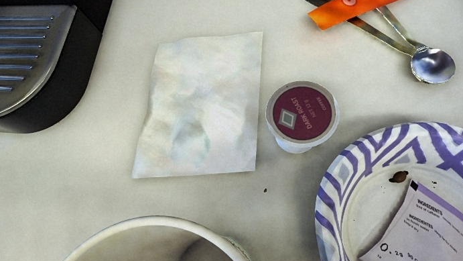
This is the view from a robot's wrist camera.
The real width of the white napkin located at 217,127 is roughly 4.1 inches.
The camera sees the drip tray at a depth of 8.4 inches.
